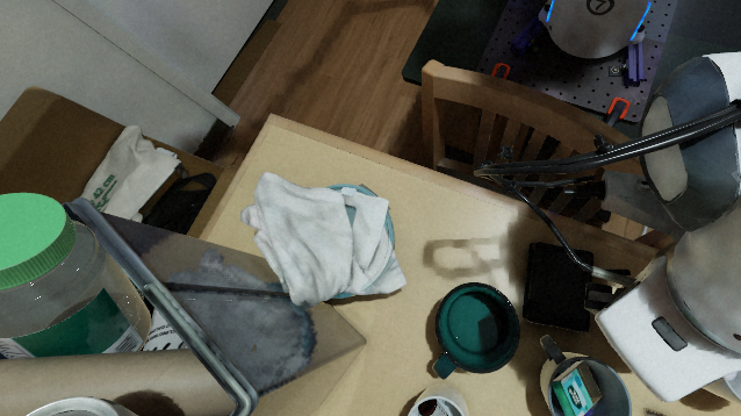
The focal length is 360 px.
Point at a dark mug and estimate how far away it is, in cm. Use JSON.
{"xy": [480, 318], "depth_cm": 52.7}
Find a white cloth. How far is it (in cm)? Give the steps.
Pixel: (311, 272)
Endpoints: (256, 245), (384, 222)
Size in the image = √((384 − 256)² + (245 − 222)²) = 130 px
Actual size ≈ 17.1 cm
Depth = focal length × actual size / size in the image = 360 × 17.1 / 130 = 47.4 cm
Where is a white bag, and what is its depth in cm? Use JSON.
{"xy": [132, 177], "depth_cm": 90.1}
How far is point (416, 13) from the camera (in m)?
1.727
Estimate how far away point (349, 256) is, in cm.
49.2
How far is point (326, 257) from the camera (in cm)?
47.7
